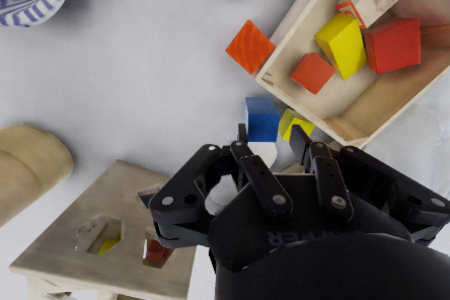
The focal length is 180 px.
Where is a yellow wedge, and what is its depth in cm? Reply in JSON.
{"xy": [346, 31], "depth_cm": 16.7}
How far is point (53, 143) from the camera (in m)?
0.232
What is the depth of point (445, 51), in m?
0.157
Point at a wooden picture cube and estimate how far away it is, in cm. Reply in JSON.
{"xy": [366, 6], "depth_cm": 15.3}
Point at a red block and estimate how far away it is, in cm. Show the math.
Pixel: (388, 36)
Edges: (390, 20), (397, 68)
Size in the image = √((397 - 390)² + (68 - 20)²) = 49 px
Real size ≈ 4.8 cm
Distance = focal length · real size / size in the image = 180 · 4.8 / 49 = 17.6 cm
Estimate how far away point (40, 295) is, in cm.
17.5
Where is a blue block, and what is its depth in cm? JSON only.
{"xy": [260, 130], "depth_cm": 17.4}
